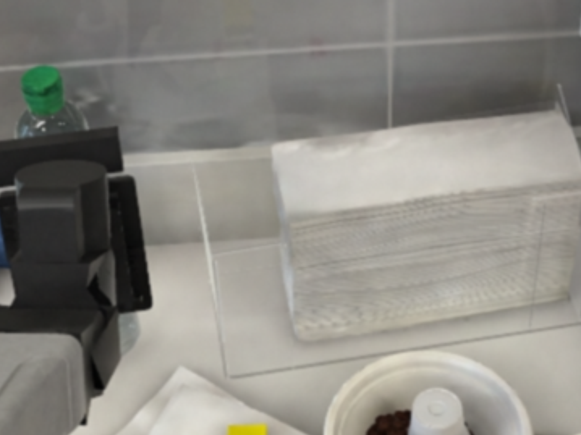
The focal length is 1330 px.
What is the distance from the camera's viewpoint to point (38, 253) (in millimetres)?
811

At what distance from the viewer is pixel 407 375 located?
1.036 m

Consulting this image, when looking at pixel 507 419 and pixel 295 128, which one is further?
pixel 295 128

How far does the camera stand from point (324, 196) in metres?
1.002

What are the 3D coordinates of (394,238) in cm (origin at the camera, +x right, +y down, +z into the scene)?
(8.1, 1.6, 103.5)

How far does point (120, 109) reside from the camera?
109.9 cm

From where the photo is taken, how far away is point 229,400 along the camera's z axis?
103.8 centimetres

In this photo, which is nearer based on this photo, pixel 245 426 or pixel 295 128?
pixel 245 426

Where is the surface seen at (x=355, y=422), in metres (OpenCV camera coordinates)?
(0.050, 0.159, 1.020)

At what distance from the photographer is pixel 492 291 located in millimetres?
1102

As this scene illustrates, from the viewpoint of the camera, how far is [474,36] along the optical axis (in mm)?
1058

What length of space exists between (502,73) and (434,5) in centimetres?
9.3

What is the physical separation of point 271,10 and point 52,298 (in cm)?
32.6

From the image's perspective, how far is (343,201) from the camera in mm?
1000

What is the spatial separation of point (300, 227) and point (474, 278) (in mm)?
175

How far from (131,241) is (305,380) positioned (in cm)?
21.0
